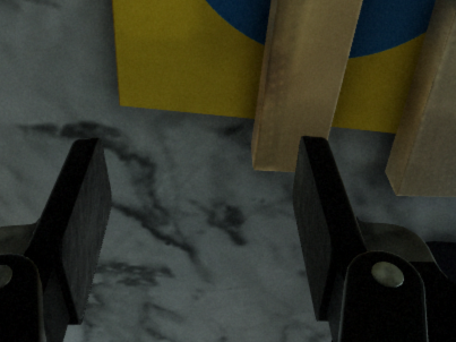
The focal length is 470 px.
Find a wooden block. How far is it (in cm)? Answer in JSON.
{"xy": [315, 0], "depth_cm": 13.7}
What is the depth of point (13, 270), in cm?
7.5
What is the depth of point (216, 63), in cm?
16.5
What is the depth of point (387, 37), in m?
0.159
